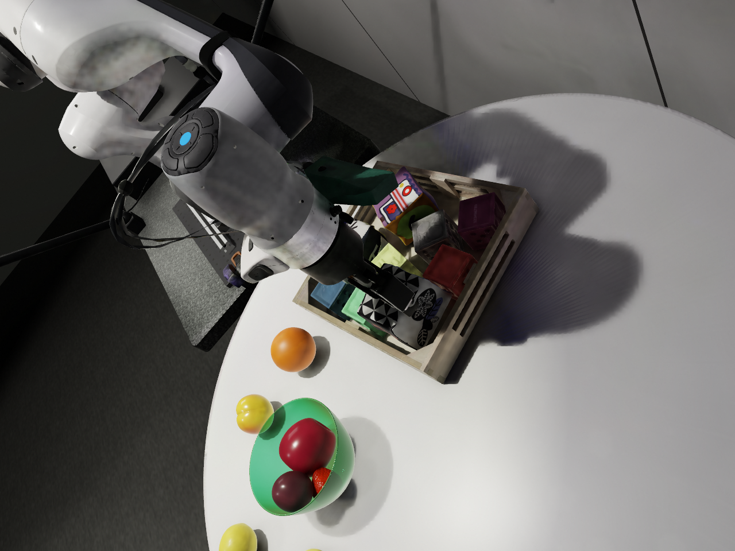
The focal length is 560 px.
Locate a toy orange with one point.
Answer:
[286,355]

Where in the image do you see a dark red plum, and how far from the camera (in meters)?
[293, 486], 0.725 meters

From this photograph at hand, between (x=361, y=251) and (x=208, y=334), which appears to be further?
(x=208, y=334)

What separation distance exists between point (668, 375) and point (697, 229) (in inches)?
7.04

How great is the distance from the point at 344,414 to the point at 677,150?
1.869ft

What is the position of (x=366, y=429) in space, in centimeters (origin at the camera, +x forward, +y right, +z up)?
(79.4, -0.1, -21.7)

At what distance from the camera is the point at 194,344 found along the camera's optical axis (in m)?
1.256

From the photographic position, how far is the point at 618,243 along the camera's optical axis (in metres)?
0.702

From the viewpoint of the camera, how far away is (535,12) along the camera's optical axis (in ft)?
4.524

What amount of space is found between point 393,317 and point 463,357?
11.8 cm

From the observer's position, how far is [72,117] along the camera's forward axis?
1.044 metres

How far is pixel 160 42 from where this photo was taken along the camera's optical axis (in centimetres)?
64.0

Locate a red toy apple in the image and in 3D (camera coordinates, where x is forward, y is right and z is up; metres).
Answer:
[311,444], at (0.754, -0.075, -0.226)

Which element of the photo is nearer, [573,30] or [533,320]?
[533,320]

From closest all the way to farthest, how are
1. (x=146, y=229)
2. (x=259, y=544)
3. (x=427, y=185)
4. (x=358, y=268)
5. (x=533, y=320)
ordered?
(x=358, y=268)
(x=533, y=320)
(x=259, y=544)
(x=427, y=185)
(x=146, y=229)

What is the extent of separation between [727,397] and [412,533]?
1.244 feet

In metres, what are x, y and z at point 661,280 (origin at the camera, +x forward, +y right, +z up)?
(0.650, 0.339, -0.006)

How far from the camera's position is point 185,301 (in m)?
1.357

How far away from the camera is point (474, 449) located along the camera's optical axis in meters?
0.688

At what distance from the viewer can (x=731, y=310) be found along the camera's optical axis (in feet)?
1.948
